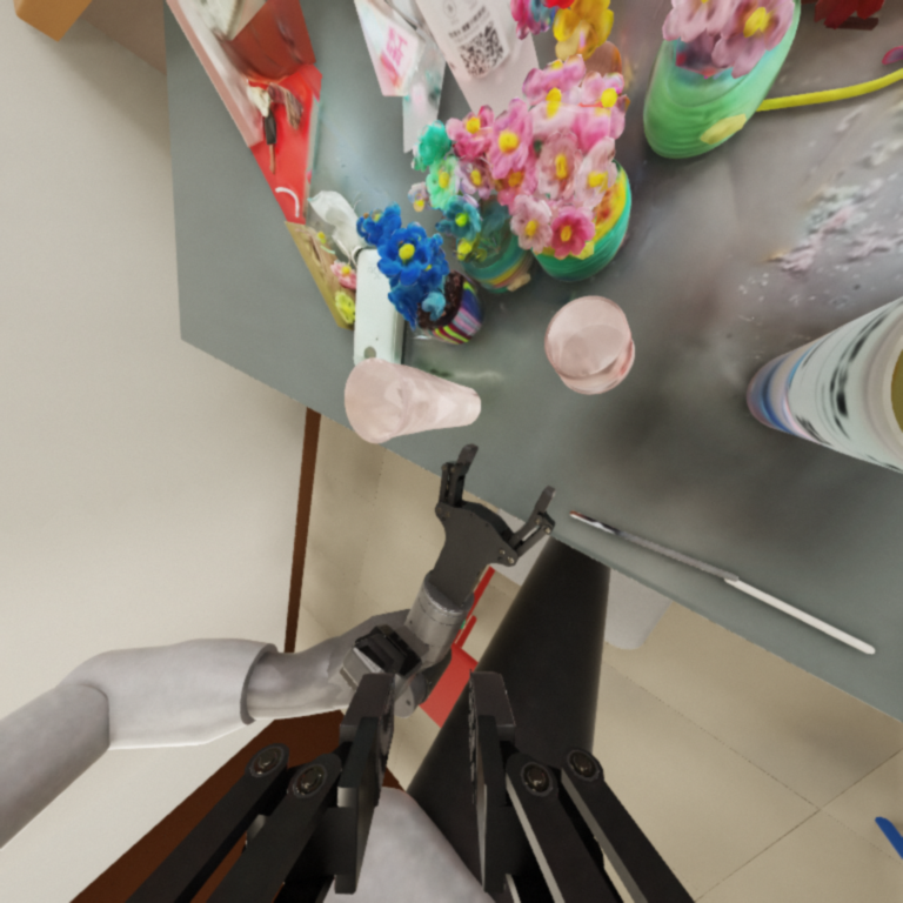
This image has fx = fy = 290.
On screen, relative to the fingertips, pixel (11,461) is higher.
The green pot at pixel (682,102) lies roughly 0.373 meters from the fingertips.
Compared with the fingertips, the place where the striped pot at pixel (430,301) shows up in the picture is higher.
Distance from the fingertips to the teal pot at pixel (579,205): 0.292 meters.
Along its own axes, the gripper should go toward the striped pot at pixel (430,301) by 0.013 meters left and 0.213 meters up.
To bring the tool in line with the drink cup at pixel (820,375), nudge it right.
